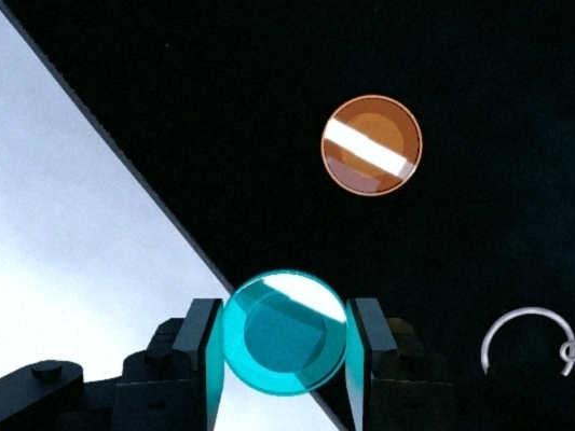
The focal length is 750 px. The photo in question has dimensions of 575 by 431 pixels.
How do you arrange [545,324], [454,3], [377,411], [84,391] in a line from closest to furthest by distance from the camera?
[377,411] → [84,391] → [454,3] → [545,324]

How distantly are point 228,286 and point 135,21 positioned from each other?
0.086 meters

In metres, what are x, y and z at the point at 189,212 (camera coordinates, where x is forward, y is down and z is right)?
(0.238, -0.001, -0.031)

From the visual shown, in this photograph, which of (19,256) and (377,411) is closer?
(377,411)

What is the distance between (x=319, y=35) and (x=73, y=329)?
0.121 m

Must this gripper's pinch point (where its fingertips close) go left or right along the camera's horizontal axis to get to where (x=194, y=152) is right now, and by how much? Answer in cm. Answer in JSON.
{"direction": "left", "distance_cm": 2.8}

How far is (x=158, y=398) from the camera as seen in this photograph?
108 mm

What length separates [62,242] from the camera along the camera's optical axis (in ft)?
0.776

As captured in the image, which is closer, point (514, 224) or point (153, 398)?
point (153, 398)

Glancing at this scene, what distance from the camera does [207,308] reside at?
168 mm

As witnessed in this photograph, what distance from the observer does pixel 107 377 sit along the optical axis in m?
0.246

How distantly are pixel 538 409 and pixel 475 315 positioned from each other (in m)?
0.129

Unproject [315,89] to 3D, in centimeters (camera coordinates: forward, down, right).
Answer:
(23.1, -3.8, 0.9)

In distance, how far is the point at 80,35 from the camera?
227 millimetres

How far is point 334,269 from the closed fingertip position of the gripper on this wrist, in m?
0.070

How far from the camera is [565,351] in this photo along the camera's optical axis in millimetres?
248

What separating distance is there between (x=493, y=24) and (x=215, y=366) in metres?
0.136

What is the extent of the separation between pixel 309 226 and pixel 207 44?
64 millimetres

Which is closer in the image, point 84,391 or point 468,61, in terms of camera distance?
point 84,391

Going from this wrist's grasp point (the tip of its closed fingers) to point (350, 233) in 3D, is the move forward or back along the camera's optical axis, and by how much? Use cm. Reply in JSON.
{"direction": "forward", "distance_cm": 6.5}

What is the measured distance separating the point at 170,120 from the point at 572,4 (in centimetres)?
12.6

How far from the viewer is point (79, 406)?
0.419 feet

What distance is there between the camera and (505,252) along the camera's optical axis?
24.1 centimetres

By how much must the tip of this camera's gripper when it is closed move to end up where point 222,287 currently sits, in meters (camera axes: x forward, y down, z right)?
(0.065, -0.008, -0.020)

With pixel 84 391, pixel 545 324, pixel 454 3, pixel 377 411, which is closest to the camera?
pixel 377 411

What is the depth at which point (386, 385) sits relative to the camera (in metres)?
0.112

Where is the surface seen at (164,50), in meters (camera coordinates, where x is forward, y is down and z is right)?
(0.228, -0.050, -0.037)
